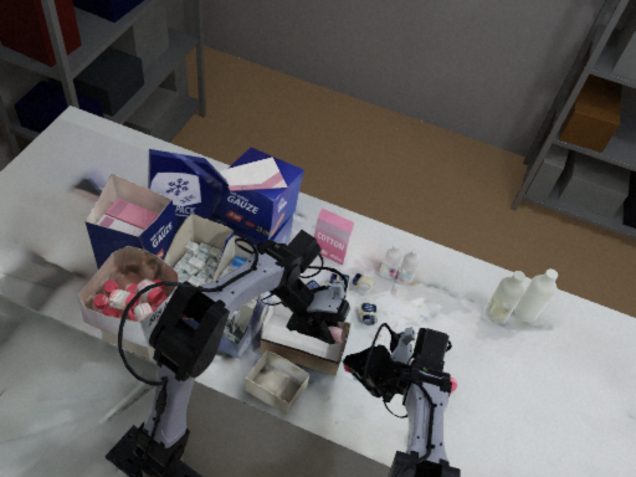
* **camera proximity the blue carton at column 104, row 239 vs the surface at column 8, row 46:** blue carton at column 104, row 239
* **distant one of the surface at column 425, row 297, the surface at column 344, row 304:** surface at column 425, row 297
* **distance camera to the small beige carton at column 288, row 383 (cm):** 141
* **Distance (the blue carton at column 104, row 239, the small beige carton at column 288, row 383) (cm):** 51
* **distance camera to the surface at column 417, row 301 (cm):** 159
